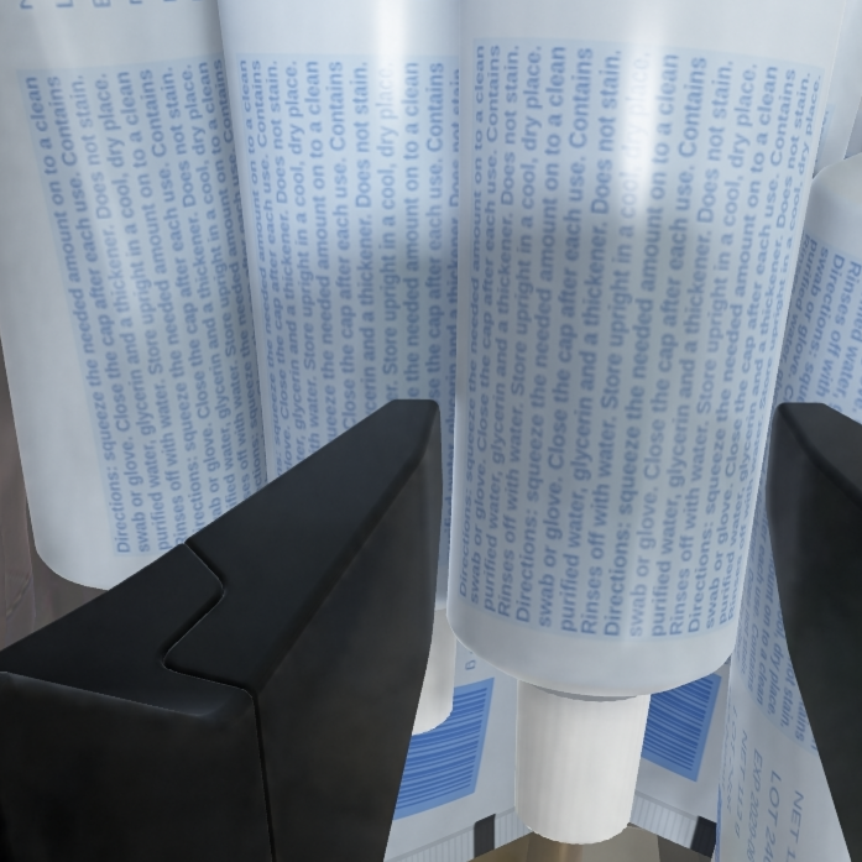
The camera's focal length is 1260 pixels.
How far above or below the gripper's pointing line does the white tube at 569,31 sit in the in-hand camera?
1.1 inches up
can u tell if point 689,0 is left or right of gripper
right
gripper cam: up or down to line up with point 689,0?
up
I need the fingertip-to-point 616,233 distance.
about 1.4 inches
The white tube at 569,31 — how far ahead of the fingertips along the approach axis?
about 1.7 inches
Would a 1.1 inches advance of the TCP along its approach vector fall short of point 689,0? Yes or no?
yes
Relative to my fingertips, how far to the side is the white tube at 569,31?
0.1 inches to the left
